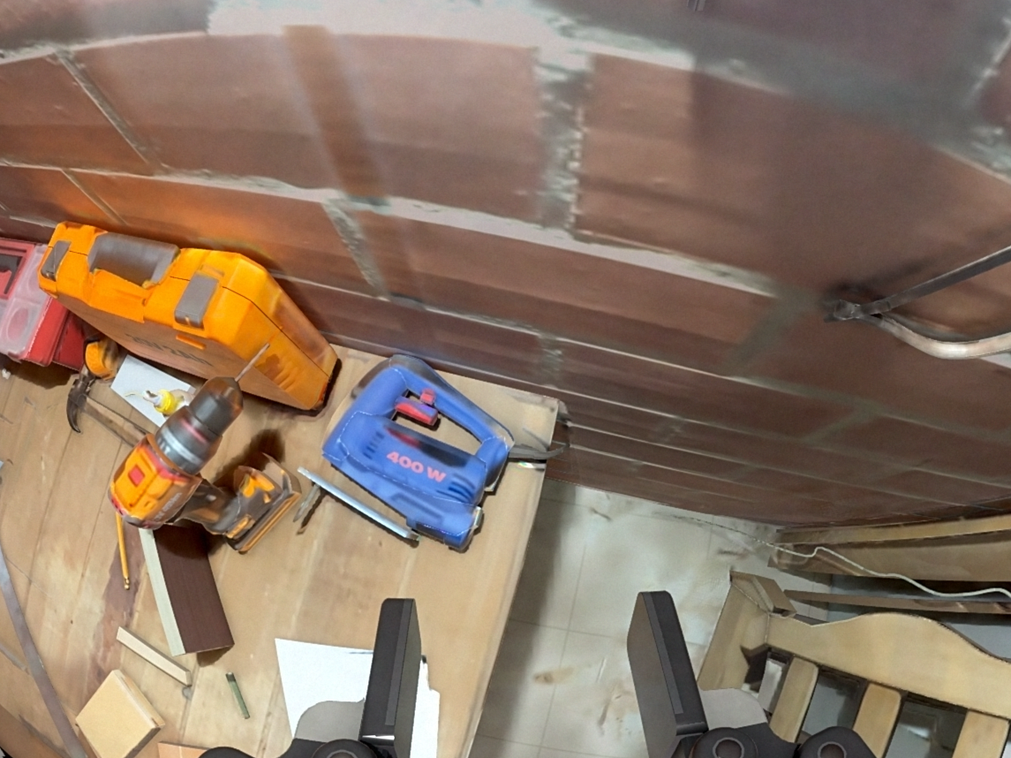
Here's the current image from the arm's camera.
Prompt: The blue jigsaw at (403,473) width? [millimetres]
Response: 190

Prompt: What's the distance from my viewpoint to the orange tool case? [millimetres]
Response: 491

